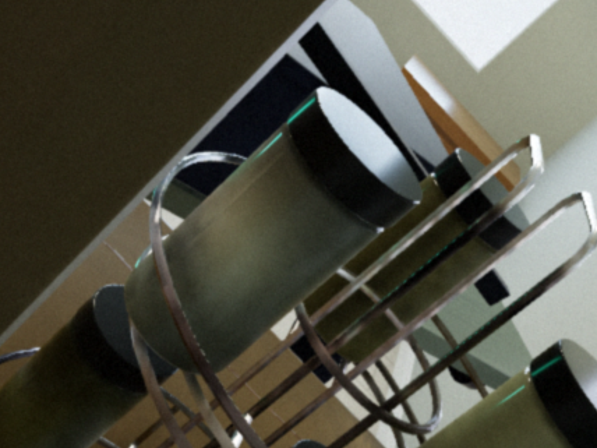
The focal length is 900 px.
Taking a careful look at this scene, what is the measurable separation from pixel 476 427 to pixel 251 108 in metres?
0.63

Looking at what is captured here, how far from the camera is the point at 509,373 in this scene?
1279mm

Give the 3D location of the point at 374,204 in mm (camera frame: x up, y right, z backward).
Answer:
(5, 21, -244)

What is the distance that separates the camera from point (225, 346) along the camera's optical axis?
0.27 m

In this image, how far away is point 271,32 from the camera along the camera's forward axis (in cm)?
15.4

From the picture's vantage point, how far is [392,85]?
3.550 ft

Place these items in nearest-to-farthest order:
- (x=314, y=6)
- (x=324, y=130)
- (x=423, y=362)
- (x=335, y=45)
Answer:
(x=314, y=6), (x=324, y=130), (x=423, y=362), (x=335, y=45)

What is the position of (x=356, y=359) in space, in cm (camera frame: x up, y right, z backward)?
(-5.4, 2.3, -36.0)

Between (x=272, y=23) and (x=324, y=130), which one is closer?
(x=272, y=23)

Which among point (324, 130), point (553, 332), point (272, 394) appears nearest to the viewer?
point (324, 130)

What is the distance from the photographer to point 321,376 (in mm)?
1579

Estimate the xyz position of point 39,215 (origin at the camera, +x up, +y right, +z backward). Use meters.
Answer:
(0.002, -0.051, -0.181)

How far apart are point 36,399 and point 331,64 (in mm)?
514

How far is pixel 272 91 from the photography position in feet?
2.83

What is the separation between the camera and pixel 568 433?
0.25 metres

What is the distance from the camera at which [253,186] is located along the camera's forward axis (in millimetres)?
253

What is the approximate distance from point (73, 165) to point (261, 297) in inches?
3.78

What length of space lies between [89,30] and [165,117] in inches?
0.80

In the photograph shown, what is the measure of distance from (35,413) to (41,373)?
0.02 meters

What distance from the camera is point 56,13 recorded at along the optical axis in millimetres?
165

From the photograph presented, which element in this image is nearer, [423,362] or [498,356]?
[423,362]

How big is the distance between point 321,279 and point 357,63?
785mm

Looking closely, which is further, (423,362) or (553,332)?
(553,332)
